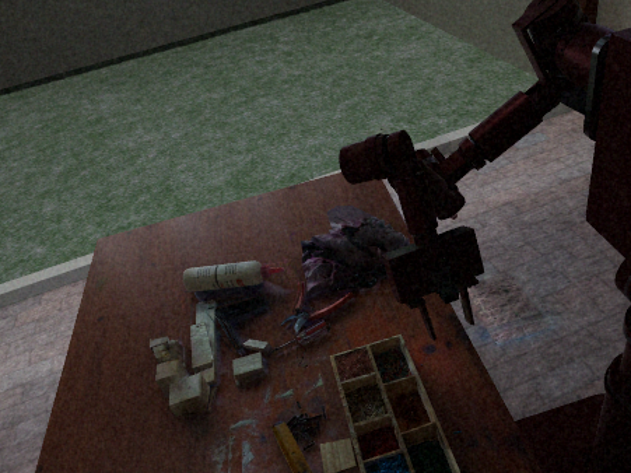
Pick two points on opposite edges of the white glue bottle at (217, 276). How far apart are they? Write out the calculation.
Actual span ≈ 18.9 cm
Endpoints: (183, 280), (260, 272)
Span in the image = √((260 - 183)² + (280 - 272)²) = 77 px
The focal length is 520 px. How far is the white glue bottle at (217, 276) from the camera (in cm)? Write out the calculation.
Distance = focal length · actual span / span in the image = 520 · 18.9 / 77 = 127.6 cm
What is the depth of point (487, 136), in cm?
97.0
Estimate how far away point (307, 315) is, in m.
1.138
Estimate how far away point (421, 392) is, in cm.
89.6
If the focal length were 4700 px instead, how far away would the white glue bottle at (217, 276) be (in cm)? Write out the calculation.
Distance = focal length · actual span / span in the image = 4700 · 18.9 / 77 = 1153.6 cm
